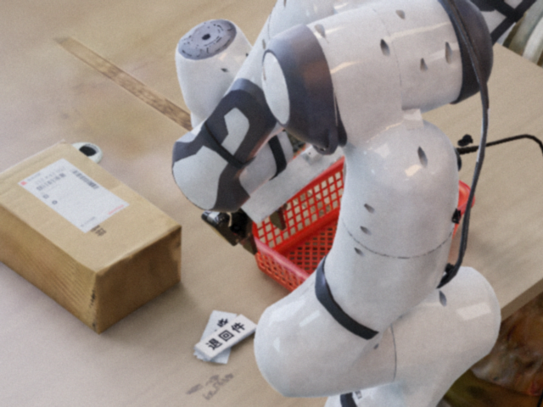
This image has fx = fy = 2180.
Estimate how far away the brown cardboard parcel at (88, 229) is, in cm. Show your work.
True size ~ 17.1 cm
Opposite edges: (42, 291), (123, 183)
Size in pixels = sqrt((123 - 42)**2 + (291 - 183)**2) = 135 px
Distance from the camera = focal length * true size / size in pixels = 2180 * 17.1 / 135 = 276.1 cm
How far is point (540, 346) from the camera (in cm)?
305.3
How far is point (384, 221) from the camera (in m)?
1.999
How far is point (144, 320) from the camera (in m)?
2.719
